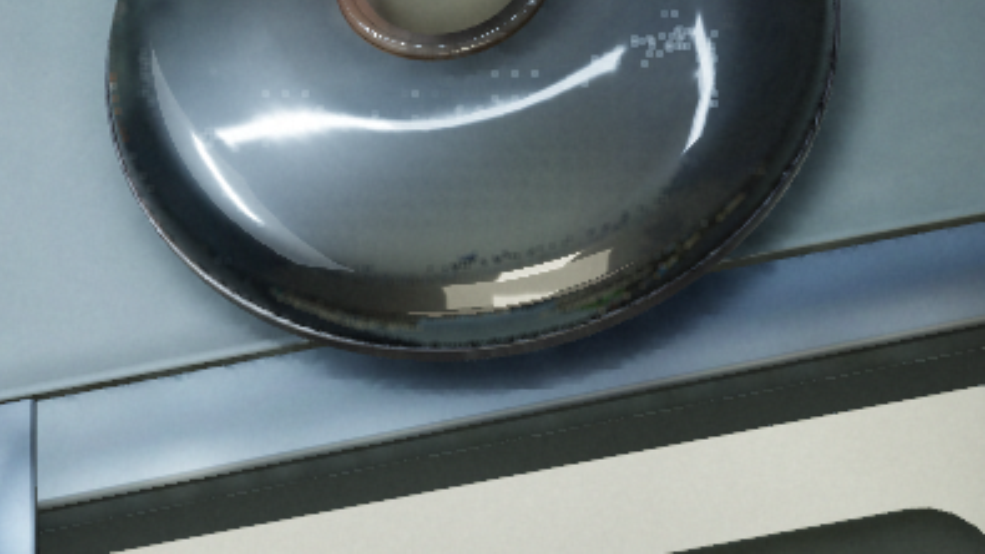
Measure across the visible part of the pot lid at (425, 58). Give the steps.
Actual size ≈ 10.8 cm
Opposite edges: (105, 58), (837, 58)
Size in pixels = 837 - 105 = 732 px
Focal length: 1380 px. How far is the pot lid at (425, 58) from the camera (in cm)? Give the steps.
Distance = focal length × actual size / size in pixels = 1380 × 10.8 / 732 = 20.4 cm
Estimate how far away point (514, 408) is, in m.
0.19
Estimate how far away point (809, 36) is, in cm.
19.4
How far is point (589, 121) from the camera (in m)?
0.19
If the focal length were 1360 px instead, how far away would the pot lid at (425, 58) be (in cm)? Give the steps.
Distance = focal length × actual size / size in pixels = 1360 × 10.8 / 732 = 20.1 cm
